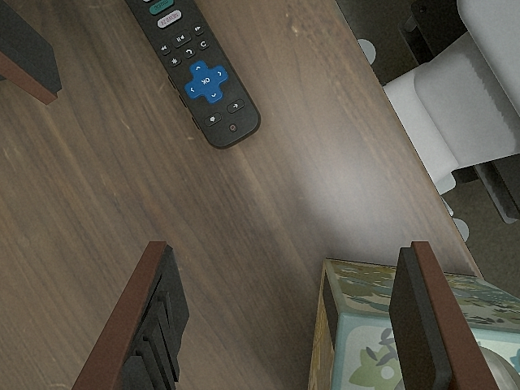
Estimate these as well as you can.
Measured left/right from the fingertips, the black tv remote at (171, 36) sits 0.081 metres to the left.
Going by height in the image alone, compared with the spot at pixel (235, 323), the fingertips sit higher.
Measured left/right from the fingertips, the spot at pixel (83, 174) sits 0.149 metres to the left.
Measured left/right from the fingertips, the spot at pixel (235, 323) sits 0.042 metres to the left.
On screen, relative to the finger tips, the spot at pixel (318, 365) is lower.
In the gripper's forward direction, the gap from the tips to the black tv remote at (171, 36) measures 0.211 metres.
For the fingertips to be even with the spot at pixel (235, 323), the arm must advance 0.116 metres.
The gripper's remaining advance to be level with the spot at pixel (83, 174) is 0.176 metres.
